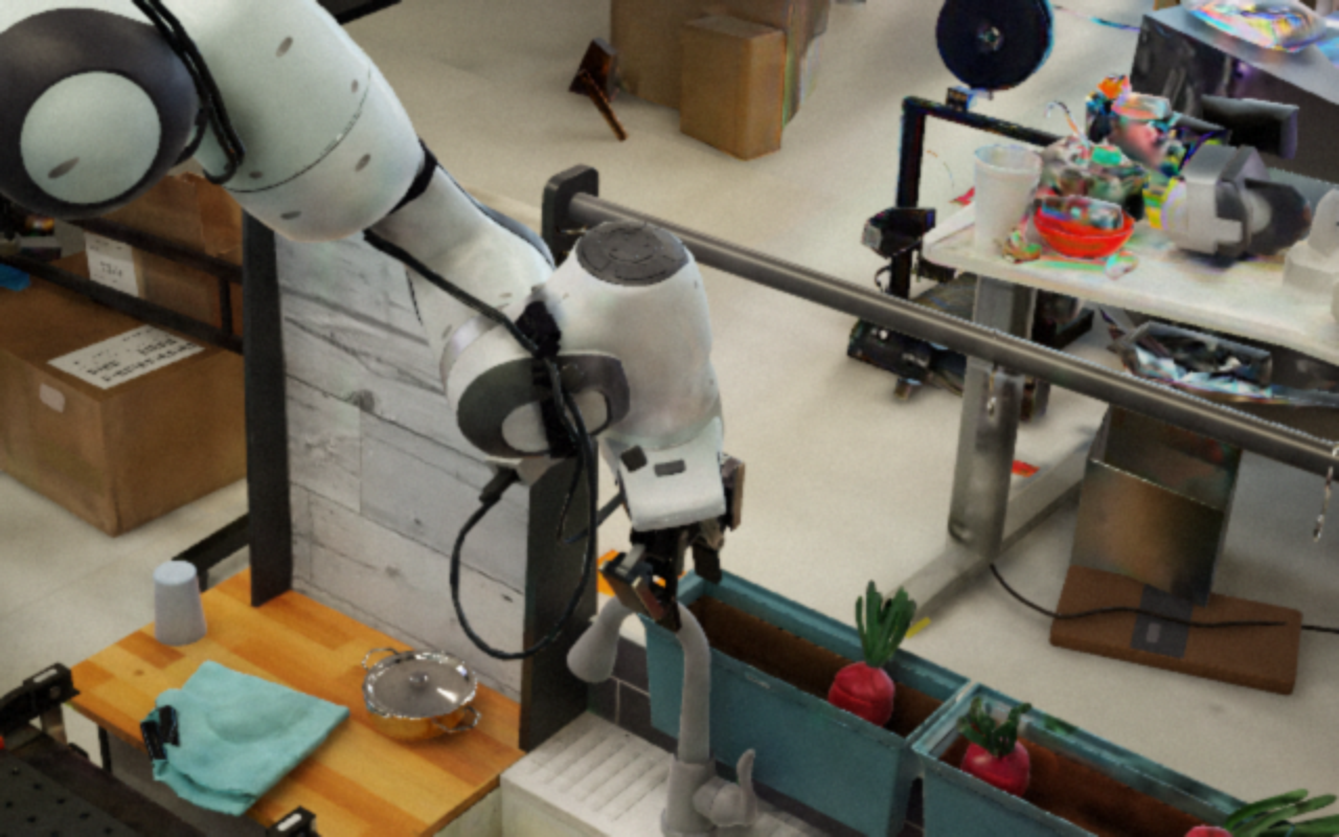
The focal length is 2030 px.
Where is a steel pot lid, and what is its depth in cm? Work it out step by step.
Position in the image: (442, 685)
Opposite edges: (362, 685), (476, 685)
Span in pixels = 476 - 362 = 114 px
Real span: about 9.9 cm
Depth = focal length * real span / span in pixels = 2030 * 9.9 / 114 = 176.3 cm
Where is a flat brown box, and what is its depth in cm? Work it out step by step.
Position in the image: (1149, 637)
Opposite edges: (1056, 605), (1298, 654)
Span in pixels = sqrt((1298 - 1056)^2 + (654 - 605)^2) = 247 px
Real span: about 34.1 cm
Depth = focal length * real span / span in pixels = 2030 * 34.1 / 247 = 280.3 cm
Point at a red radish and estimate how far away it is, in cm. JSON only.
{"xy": [863, 679], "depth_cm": 157.9}
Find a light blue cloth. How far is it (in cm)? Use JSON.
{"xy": [273, 733], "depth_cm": 174.4}
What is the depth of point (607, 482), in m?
3.247
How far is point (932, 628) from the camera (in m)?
2.923
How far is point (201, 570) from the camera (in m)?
2.898
